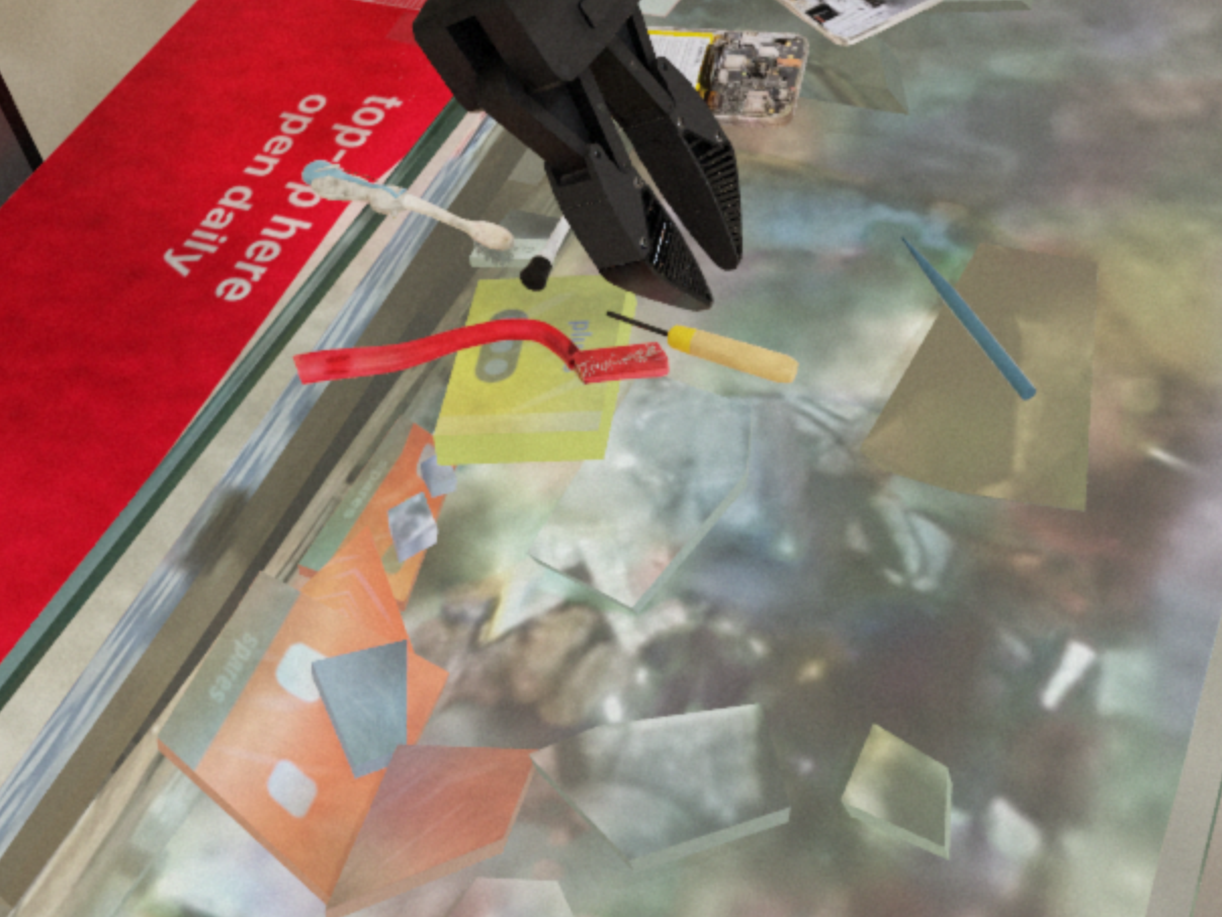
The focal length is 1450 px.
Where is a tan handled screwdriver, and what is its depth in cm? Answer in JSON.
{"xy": [747, 359], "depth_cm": 66.1}
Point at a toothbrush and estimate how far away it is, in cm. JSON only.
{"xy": [316, 175], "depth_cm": 78.7}
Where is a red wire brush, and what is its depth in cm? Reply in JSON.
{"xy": [363, 363], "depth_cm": 68.7}
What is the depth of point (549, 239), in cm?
72.8
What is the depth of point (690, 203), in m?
0.632
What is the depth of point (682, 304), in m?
0.628
